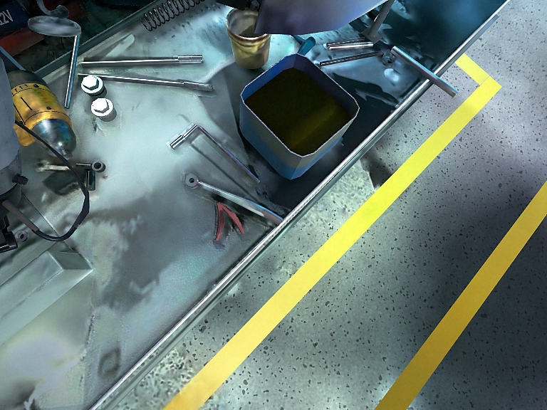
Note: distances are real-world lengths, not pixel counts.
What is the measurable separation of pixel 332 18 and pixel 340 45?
1.256 ft

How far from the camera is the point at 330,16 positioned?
316mm

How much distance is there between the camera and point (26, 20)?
1.204 meters

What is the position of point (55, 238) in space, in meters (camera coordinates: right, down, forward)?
(-0.266, 0.041, 0.344)

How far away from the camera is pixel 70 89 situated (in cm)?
55.4

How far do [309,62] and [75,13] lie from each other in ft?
4.842

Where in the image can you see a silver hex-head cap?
(102, 104)

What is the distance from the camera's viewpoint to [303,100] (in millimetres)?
519

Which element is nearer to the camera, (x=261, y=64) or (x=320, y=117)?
(x=320, y=117)

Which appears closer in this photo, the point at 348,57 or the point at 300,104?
the point at 300,104

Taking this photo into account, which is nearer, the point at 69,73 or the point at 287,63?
the point at 287,63

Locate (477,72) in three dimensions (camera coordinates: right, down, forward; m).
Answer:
(1.205, -0.784, 1.667)

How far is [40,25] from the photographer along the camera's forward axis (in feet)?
1.161

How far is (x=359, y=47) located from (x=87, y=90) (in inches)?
23.40

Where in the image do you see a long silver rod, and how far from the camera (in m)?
(190, 59), 0.597 m

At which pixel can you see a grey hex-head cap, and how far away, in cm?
(95,82), 54.0 cm

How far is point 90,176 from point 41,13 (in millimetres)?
1327

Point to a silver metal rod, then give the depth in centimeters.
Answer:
(199, 85), 58.7 centimeters

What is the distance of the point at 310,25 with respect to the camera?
0.328 meters

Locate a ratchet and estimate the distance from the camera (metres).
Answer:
[271,214], 0.533 metres

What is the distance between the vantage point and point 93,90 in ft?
1.789

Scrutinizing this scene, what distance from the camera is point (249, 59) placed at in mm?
588
